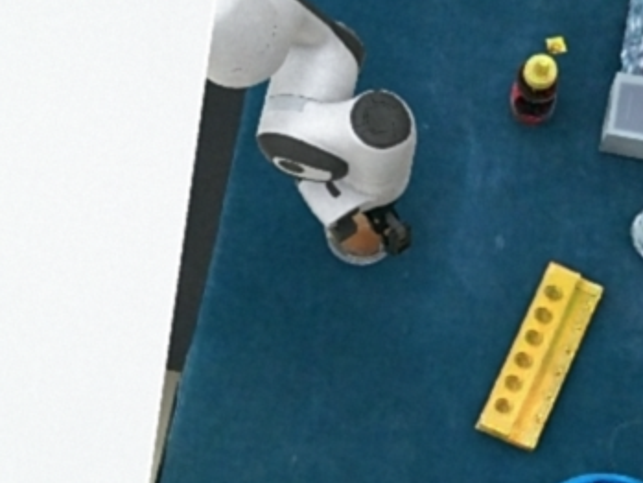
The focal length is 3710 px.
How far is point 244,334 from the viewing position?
14.812 feet

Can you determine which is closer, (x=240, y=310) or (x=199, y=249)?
(x=240, y=310)

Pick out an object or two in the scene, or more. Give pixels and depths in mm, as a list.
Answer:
- yellow block [544, 364]: 4503 mm
- dark sauce bottle [540, 111]: 4560 mm

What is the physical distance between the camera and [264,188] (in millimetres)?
4575

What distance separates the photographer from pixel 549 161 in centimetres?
460.0

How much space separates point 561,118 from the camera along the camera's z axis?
4.618 metres

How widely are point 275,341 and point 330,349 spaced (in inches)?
2.67

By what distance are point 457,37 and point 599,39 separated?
0.179 metres

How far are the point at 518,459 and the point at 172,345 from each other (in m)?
0.717

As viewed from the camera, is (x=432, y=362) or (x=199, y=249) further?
(x=199, y=249)

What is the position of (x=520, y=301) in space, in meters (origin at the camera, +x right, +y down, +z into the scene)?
(0.244, 0.073, 4.540)

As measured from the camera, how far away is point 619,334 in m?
4.531

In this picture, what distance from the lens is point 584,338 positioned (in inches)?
178.28

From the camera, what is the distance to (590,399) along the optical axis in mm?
4504

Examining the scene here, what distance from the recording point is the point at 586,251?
14.973ft

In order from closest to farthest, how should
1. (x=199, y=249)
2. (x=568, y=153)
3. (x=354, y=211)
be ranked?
(x=354, y=211) < (x=568, y=153) < (x=199, y=249)

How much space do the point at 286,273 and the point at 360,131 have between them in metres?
0.417

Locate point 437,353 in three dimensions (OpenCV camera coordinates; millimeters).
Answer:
(141, 136, 4516)
